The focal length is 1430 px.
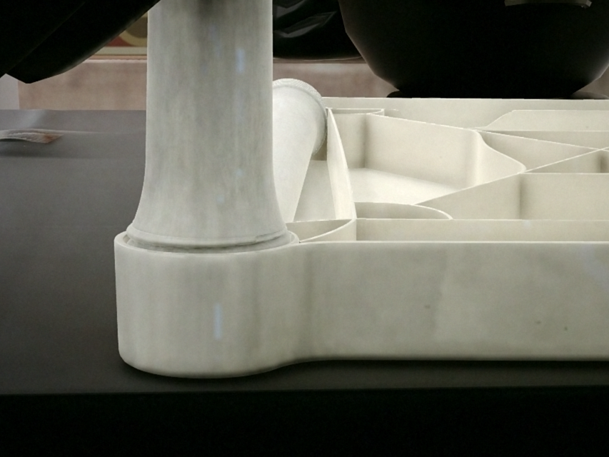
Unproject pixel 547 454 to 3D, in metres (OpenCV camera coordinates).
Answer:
(0.074, 0.069, 0.437)

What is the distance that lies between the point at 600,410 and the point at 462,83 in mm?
1349

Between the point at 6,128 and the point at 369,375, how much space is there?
2.424ft

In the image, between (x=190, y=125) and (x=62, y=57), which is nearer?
(x=62, y=57)

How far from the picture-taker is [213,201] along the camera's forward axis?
0.438m

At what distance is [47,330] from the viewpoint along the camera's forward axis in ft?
1.652

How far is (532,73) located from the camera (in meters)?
1.747

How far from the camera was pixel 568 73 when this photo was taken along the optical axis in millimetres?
1768

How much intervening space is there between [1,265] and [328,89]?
1.574 m

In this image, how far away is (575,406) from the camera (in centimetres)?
43.9

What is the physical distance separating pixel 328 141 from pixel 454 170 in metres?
0.111

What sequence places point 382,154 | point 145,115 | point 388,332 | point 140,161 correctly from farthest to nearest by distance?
point 145,115, point 140,161, point 382,154, point 388,332

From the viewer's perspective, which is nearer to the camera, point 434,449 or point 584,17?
point 434,449

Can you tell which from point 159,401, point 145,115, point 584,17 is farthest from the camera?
point 584,17

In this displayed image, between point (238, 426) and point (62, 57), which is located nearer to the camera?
point (62, 57)

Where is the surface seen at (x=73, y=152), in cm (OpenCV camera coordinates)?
(-15.9, -5.2, 98.7)

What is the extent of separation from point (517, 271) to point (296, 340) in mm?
74

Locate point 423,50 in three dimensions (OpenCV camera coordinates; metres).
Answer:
(0.145, -0.218, 1.748)

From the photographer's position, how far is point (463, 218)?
58.5cm

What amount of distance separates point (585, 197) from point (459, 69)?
1.128 metres

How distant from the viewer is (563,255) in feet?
1.500

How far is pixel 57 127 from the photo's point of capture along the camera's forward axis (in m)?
1.145

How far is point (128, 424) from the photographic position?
42.7 centimetres
